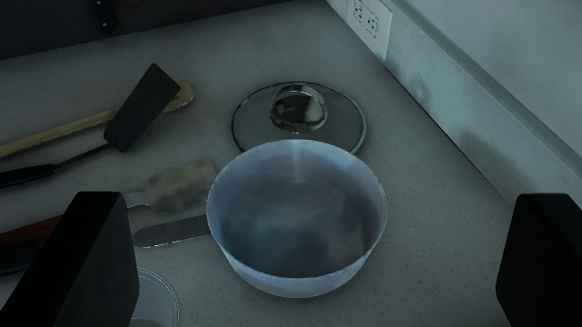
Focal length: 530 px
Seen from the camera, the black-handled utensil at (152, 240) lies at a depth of 57.3 centimetres.
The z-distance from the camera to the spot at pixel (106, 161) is 65.9 centimetres.
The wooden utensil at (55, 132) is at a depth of 68.2 centimetres.
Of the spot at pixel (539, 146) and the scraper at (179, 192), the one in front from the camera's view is the spot at pixel (539, 146).
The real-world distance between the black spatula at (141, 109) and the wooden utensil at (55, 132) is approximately 11.4 centimetres.
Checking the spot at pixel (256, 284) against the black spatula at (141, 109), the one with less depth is the spot at pixel (256, 284).
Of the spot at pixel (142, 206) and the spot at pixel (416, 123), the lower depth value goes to the spot at pixel (142, 206).
